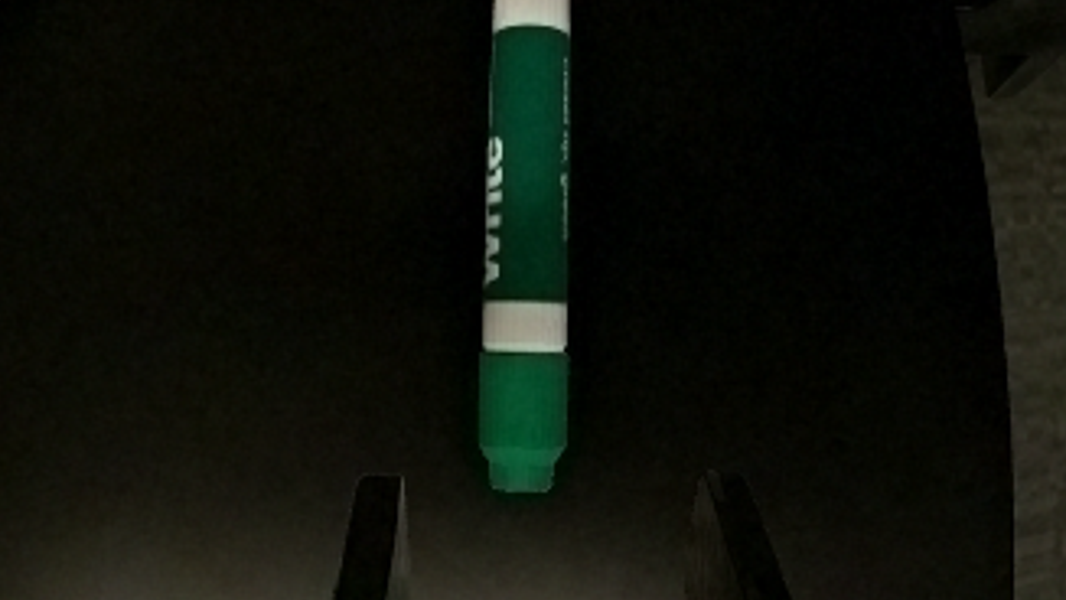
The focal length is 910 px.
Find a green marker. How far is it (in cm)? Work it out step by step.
Position in the image: (539, 262)
Edges: (489, 154), (570, 156)
Size in pixels = √((570 - 489)² + (156 - 154)²) = 81 px
Physical size ≈ 1.8 cm
Distance = focal length × physical size / size in pixels = 910 × 1.8 / 81 = 20.2 cm
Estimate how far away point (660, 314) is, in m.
0.218
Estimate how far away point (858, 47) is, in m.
0.225
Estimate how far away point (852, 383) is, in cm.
21.8
